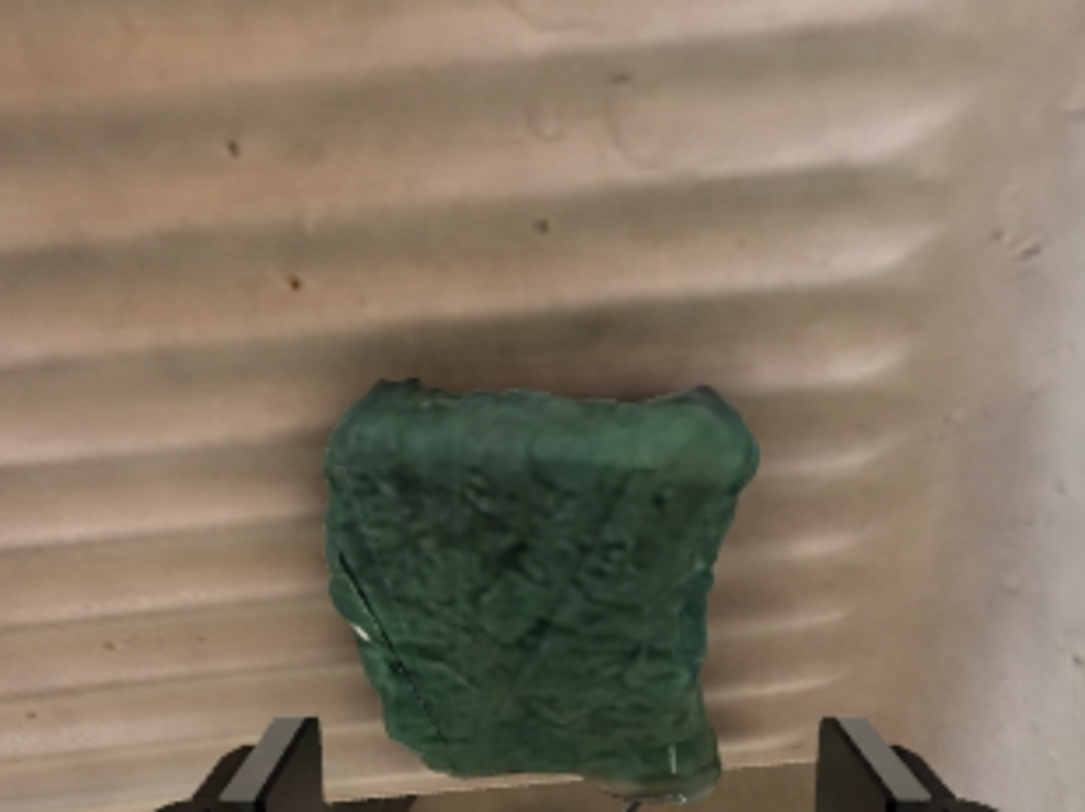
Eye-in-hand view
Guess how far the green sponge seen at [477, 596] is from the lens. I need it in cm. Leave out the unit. 21.5
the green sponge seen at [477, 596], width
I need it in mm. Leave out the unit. 75
